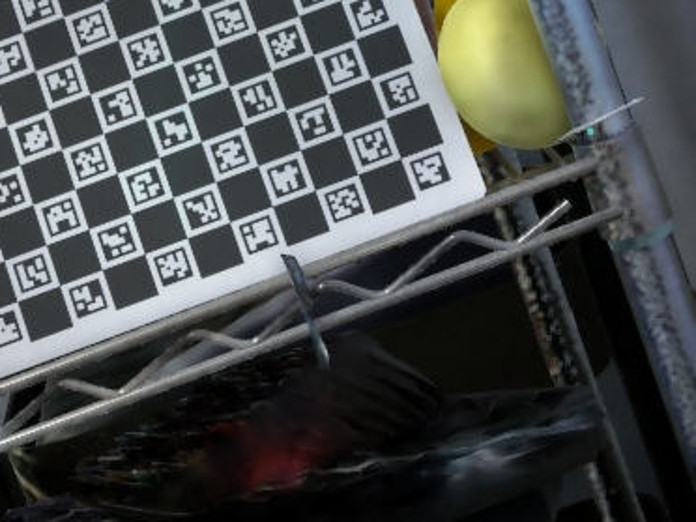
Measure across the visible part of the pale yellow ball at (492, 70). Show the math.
True size ≈ 4.7 cm
Endpoints: (445, 88), (545, 52)
Size in the image = √((545 − 445)² + (88 − 52)²) = 106 px
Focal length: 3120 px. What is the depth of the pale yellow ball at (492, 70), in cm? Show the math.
Depth = focal length × true size / size in the image = 3120 × 4.7 / 106 = 138.3 cm
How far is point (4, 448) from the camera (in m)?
1.357
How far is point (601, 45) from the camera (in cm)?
135.0
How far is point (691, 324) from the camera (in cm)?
137.3
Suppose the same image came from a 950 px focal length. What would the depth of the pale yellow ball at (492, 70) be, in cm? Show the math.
Depth = focal length × true size / size in the image = 950 × 4.7 / 106 = 42.1 cm
